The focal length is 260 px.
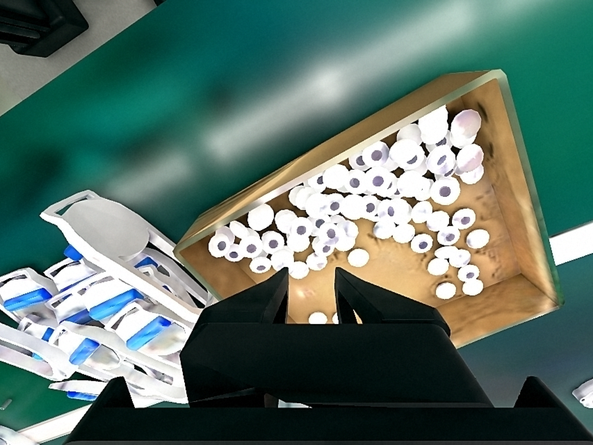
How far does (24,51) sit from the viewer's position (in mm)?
632

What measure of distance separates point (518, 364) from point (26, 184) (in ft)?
1.85

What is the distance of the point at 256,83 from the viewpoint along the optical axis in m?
0.19

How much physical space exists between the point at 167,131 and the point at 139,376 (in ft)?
0.82

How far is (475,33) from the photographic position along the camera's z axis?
176mm

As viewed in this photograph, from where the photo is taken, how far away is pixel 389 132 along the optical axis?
0.15 meters

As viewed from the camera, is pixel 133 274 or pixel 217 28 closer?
pixel 217 28

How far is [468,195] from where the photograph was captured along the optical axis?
0.22 m

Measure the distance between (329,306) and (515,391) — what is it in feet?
1.05

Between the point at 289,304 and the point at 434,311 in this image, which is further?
the point at 289,304

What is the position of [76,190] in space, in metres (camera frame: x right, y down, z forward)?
(-0.185, -0.027, 0.227)

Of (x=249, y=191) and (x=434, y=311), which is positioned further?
(x=249, y=191)

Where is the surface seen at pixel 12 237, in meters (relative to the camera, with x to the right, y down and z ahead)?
(-0.260, 0.014, 0.248)

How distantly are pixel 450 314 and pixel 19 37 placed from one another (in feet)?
3.19

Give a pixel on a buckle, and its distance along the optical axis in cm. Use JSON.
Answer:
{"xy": [101, 349], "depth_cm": 23.9}

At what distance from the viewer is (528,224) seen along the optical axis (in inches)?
7.59

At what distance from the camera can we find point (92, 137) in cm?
20.8

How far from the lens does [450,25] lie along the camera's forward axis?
0.17 meters
